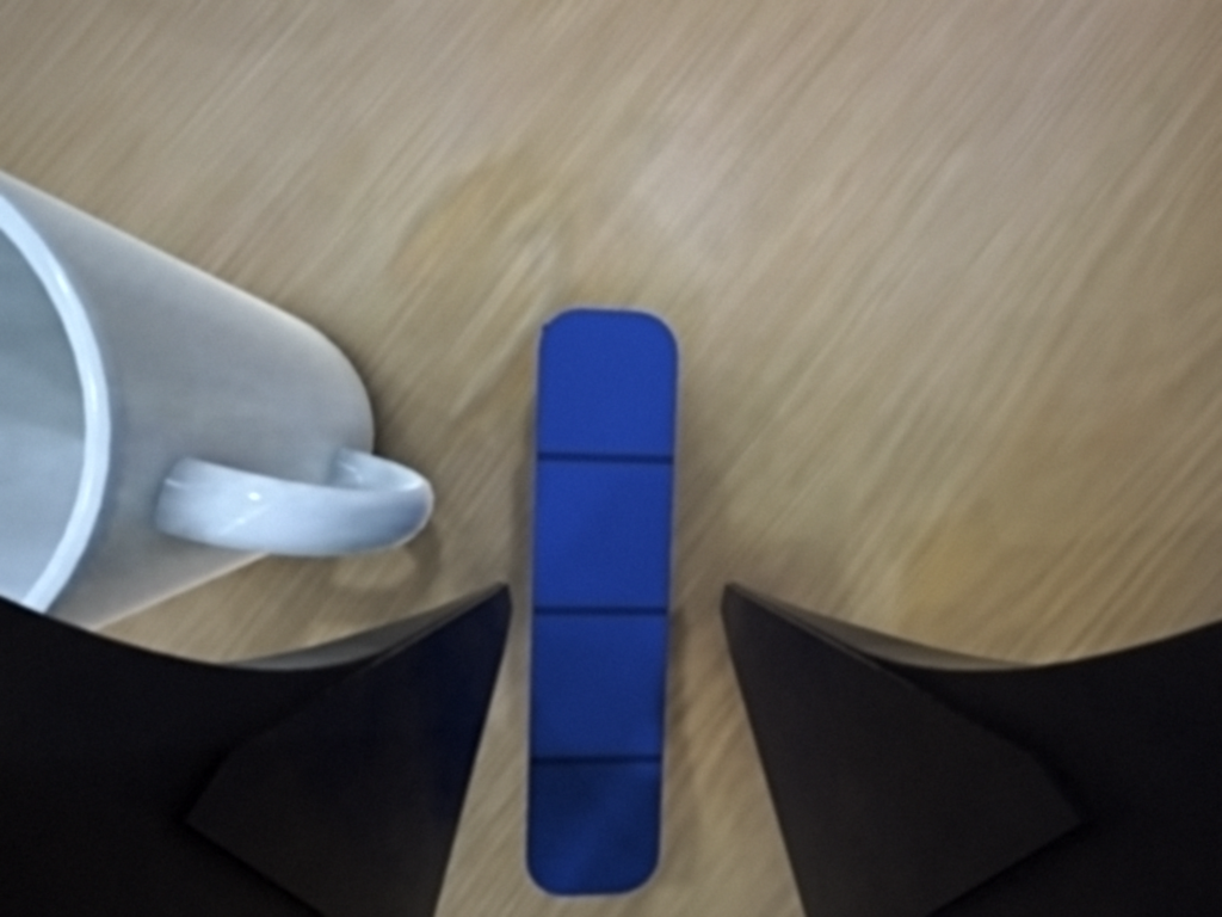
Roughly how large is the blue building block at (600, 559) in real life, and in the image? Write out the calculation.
Real size: about 12.3 cm
Opposite edges: (588, 895), (609, 309)
Size in the image = sqrt((609 - 588)^2 + (895 - 309)^2) = 586 px
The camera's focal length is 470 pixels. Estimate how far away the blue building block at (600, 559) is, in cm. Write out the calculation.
Distance = focal length * real size / size in the image = 470 * 12.3 / 586 = 9.9 cm
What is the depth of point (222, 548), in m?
0.091
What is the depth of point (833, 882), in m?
0.070
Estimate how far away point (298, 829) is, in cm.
4.6
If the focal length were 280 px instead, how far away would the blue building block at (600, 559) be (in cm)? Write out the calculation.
Distance = focal length * real size / size in the image = 280 * 12.3 / 586 = 5.9 cm
